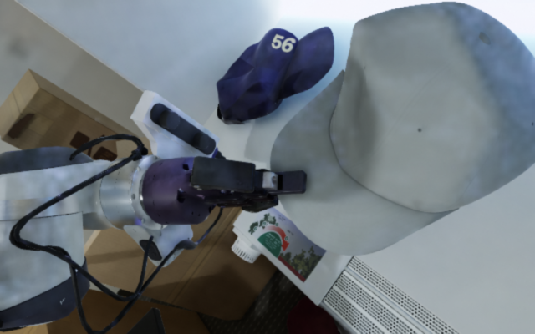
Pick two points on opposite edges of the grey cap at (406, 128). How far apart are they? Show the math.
Actual span ≈ 17.3 cm
Edge pixels: (353, 27), (450, 212)
Apparent span = √((450 − 353)² + (212 − 27)²) = 209 px
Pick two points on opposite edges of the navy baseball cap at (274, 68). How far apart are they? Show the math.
Actual span ≈ 26.3 cm
Edge pixels: (218, 103), (332, 32)
Apparent span = √((332 − 218)² + (103 − 32)²) = 134 px
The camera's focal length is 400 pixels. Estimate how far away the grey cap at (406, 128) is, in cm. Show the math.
Depth = focal length × actual span / apparent span = 400 × 17.3 / 209 = 33.1 cm
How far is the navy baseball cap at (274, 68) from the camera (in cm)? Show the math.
Depth = focal length × actual span / apparent span = 400 × 26.3 / 134 = 78.5 cm
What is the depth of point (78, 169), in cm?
44.3
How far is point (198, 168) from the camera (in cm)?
37.4
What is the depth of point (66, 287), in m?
0.410
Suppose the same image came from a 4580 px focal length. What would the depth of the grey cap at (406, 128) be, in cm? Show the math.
Depth = focal length × actual span / apparent span = 4580 × 17.3 / 209 = 379.1 cm
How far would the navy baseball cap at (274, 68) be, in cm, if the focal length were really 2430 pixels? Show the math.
Depth = focal length × actual span / apparent span = 2430 × 26.3 / 134 = 476.9 cm
